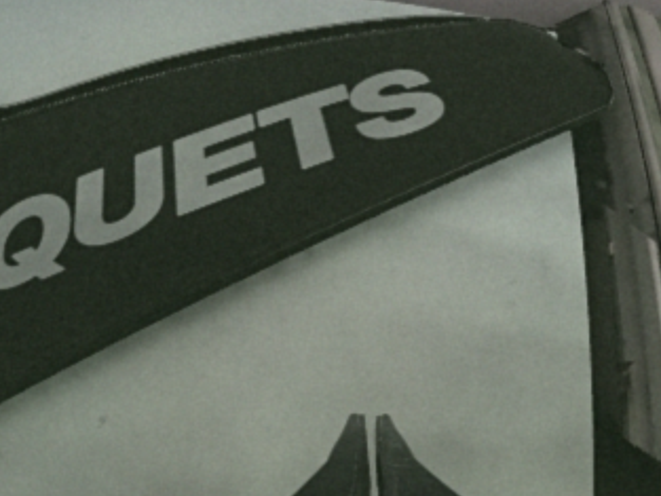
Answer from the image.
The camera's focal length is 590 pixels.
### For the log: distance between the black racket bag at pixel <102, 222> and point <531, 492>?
0.204 m

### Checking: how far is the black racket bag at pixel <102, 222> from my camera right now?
0.243 m

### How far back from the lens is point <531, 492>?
0.183 m

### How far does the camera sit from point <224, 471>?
0.189 m

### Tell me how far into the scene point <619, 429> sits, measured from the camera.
0.205 m

